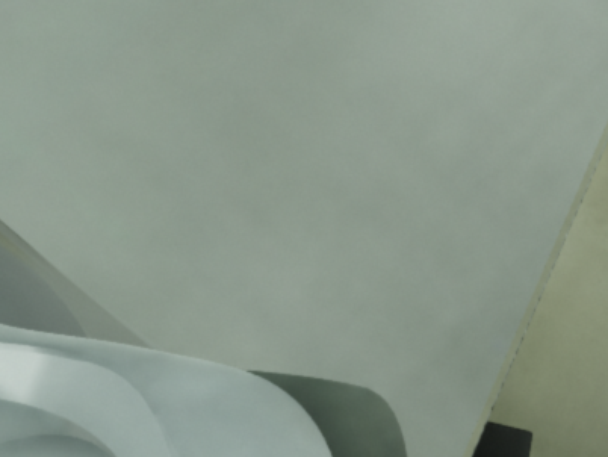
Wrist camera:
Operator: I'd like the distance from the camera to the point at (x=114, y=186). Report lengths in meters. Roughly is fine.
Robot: I'd estimate 0.34m.
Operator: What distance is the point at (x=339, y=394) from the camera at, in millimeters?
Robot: It's 100mm away.
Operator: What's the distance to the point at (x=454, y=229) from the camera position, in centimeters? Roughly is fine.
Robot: Around 33cm.
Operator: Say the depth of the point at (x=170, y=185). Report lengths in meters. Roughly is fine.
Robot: 0.34m, roughly.
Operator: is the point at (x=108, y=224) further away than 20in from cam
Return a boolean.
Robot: False
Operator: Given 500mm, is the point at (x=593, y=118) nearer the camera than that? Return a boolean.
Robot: True
